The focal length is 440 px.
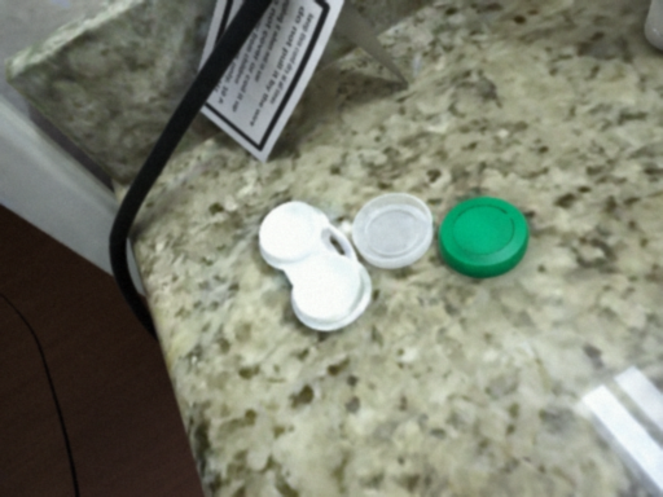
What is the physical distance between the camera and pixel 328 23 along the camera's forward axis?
165mm

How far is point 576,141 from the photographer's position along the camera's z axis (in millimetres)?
180

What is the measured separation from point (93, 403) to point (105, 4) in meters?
1.21

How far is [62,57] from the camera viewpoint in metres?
0.18

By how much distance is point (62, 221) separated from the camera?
25.0cm

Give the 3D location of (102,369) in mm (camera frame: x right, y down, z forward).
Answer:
(-616, 326, 1197)

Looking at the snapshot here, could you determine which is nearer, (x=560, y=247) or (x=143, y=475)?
(x=560, y=247)

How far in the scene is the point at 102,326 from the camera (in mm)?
1269

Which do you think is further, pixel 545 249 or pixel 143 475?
pixel 143 475

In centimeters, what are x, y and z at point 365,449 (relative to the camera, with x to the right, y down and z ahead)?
(1.1, 6.6, 14.5)

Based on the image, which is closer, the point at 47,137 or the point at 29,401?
the point at 47,137

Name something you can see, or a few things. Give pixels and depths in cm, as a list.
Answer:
- green round lid (488,242): 16.0 cm
- clear round lid (402,218): 18.3 cm
- black power cord (180,126): 18.2 cm

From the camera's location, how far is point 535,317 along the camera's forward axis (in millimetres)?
151

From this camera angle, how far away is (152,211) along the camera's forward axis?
22.8 cm

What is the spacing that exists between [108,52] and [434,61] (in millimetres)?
153

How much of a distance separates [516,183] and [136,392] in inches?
46.49

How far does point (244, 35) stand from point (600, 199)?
0.14 metres

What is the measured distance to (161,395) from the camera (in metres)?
1.11
